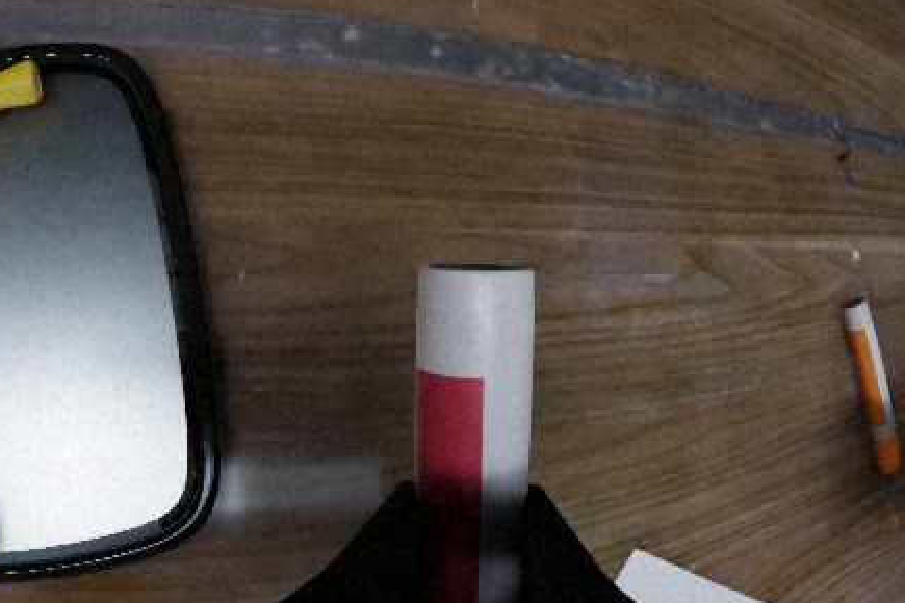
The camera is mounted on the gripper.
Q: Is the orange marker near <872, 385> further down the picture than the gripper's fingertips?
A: no
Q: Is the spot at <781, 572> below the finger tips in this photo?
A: yes
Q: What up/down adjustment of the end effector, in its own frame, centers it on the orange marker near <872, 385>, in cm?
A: down by 12.4 centimetres
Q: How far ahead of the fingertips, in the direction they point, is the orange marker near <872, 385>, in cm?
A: 20.3 centimetres
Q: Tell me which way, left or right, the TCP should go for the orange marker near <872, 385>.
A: right
